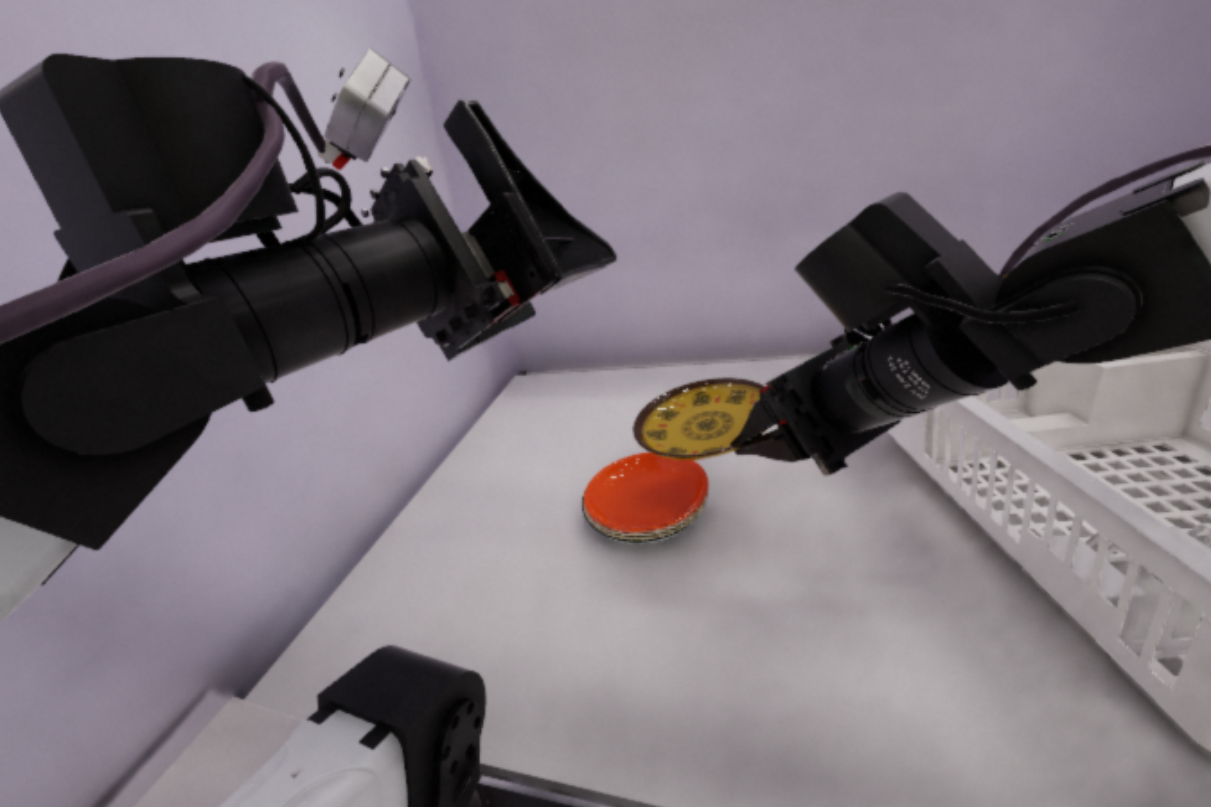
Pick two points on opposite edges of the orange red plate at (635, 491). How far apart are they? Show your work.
Actual size: about 15.1 cm
Edges: (583, 492), (707, 492)
Apparent size = 707 - 583 = 124 px
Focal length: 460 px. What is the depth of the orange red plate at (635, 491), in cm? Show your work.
Depth = focal length * actual size / apparent size = 460 * 15.1 / 124 = 56.0 cm
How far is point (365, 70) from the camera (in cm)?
23.9
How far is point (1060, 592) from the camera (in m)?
0.361
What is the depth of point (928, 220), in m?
0.264
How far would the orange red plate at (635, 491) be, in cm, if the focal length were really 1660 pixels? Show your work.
Depth = focal length * actual size / apparent size = 1660 * 15.1 / 124 = 202.1 cm
